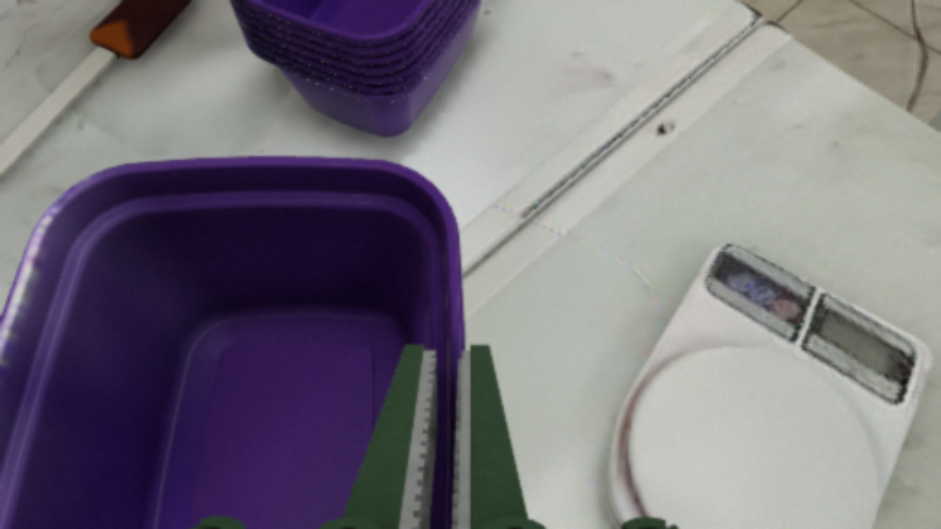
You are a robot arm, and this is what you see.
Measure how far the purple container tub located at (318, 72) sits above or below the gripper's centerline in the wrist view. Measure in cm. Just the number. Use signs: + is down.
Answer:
-5.9
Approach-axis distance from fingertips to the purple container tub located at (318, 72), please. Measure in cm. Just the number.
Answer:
27.4
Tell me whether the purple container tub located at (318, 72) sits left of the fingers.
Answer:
Yes.
